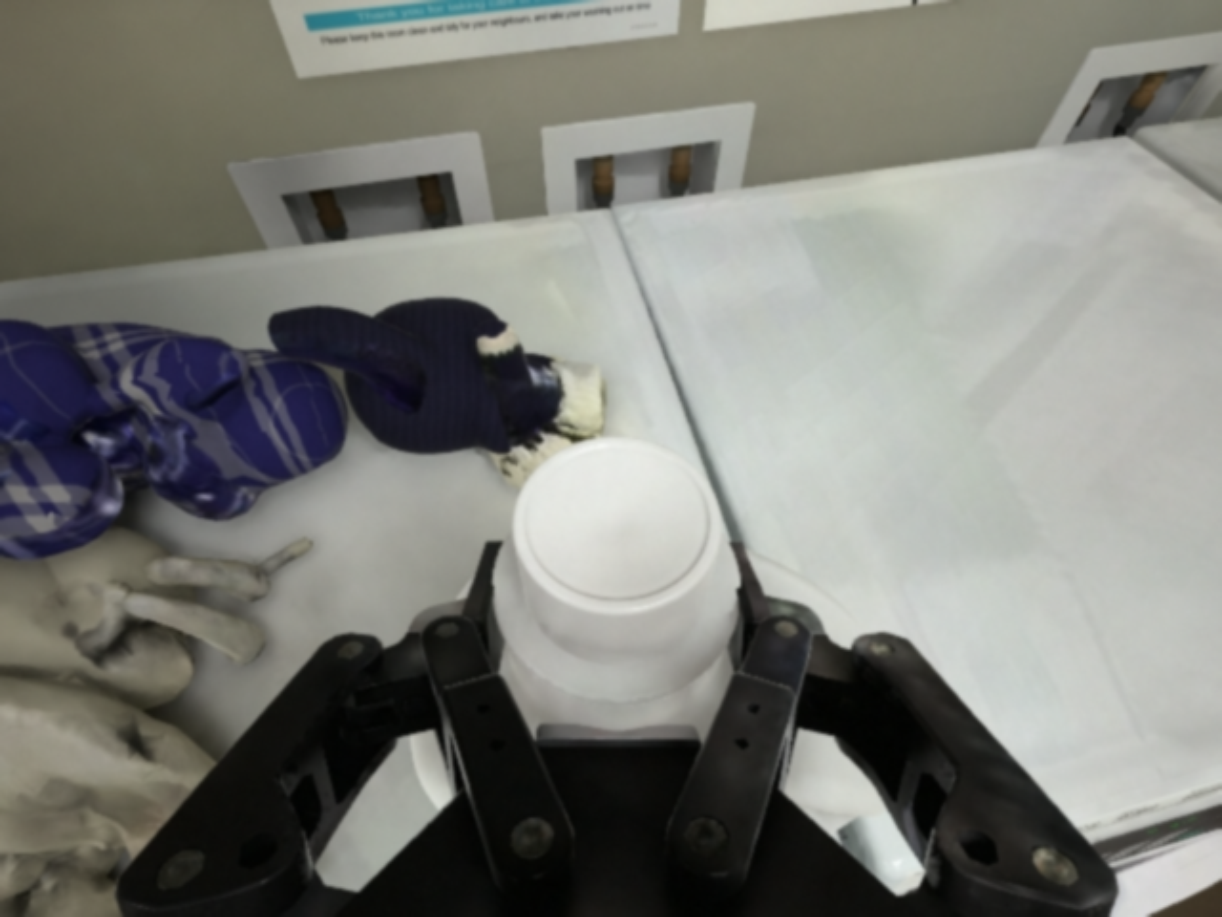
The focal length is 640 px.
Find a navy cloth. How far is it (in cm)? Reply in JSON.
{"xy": [413, 356], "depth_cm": 44.0}
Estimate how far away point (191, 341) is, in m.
0.400
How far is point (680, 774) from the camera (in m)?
0.110
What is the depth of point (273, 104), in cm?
67.2
